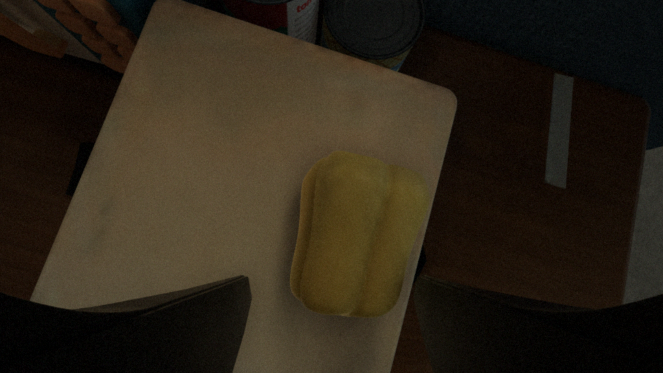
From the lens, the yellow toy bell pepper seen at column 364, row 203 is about 11 cm away.
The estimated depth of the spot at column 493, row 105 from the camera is 28 cm.
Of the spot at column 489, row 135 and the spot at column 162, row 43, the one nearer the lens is the spot at column 162, row 43.
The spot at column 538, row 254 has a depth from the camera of 27 cm.
